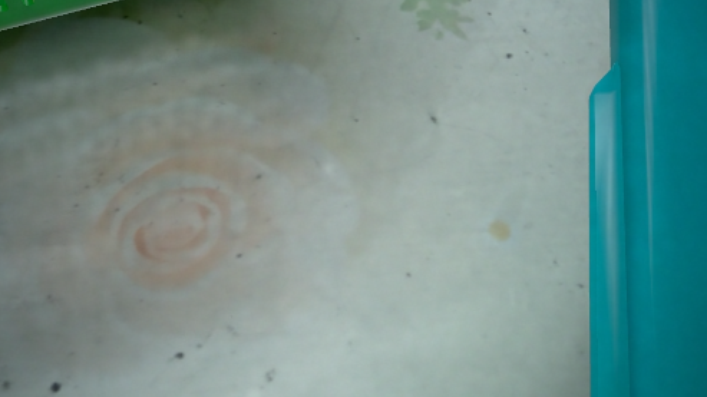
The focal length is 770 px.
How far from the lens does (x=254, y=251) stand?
0.20 m

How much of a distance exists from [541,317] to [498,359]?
0.055 feet

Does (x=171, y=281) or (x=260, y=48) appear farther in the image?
(x=260, y=48)

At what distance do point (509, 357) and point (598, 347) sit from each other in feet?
0.35

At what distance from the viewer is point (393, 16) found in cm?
24.6

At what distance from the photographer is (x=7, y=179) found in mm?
207

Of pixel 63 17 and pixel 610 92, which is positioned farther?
pixel 63 17

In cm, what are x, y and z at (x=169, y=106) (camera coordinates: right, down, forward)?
(-5.3, -2.7, 22.3)

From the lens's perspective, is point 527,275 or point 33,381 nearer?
point 33,381

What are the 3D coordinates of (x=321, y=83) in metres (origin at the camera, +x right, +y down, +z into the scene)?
(-0.009, -0.034, 0.231)

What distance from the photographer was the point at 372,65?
23.6 cm

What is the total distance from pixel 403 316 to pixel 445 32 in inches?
3.76

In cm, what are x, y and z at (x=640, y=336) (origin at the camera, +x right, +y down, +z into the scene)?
(3.3, 1.6, 9.1)

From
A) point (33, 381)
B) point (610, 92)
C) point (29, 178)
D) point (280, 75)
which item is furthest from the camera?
point (280, 75)

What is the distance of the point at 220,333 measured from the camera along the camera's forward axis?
193mm

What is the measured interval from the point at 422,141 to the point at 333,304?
2.23 inches

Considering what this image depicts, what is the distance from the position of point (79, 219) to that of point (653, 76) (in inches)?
5.94

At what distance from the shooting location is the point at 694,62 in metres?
0.11

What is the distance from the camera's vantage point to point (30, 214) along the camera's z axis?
0.665ft

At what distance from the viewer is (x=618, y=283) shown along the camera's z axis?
0.10 m

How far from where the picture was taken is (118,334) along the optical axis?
0.19 m

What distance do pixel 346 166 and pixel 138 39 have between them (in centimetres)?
7.6

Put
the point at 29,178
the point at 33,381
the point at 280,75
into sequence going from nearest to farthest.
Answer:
1. the point at 33,381
2. the point at 29,178
3. the point at 280,75
